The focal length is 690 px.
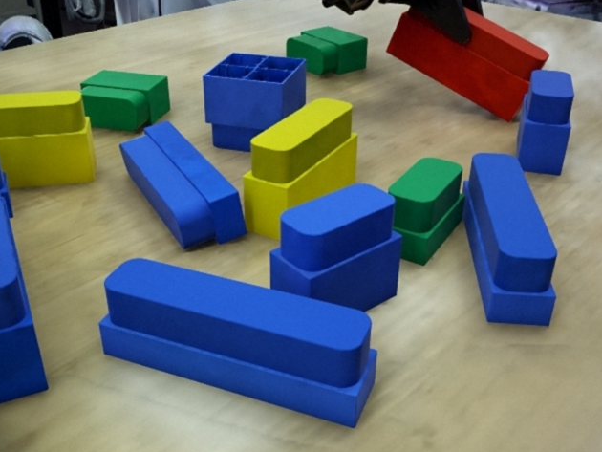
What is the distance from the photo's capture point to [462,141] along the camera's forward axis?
21.89 inches

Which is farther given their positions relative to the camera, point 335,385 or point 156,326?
point 156,326

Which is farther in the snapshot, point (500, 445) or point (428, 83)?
point (428, 83)

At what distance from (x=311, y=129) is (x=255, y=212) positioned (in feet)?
0.201

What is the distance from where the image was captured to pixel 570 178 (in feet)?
1.643

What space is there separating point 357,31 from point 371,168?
15.41 inches

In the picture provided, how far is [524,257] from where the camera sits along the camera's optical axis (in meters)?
0.335

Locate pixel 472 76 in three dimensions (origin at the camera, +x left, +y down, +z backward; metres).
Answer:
(-0.146, -0.127, -0.590)

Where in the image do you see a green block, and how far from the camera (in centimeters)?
(139, 96), 56.0 centimeters

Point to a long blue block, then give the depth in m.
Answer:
[521, 274], 0.340 m

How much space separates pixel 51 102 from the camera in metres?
0.459

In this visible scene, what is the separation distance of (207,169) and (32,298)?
0.425 feet

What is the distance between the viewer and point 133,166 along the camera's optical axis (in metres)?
0.466

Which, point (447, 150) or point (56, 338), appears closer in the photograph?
point (56, 338)

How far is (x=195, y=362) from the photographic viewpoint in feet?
1.011

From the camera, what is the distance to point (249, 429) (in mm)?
291

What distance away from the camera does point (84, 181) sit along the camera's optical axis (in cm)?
48.5

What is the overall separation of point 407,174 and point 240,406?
18.1cm

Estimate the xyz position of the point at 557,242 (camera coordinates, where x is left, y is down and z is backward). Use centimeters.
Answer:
(-15.7, 1.0, -42.4)
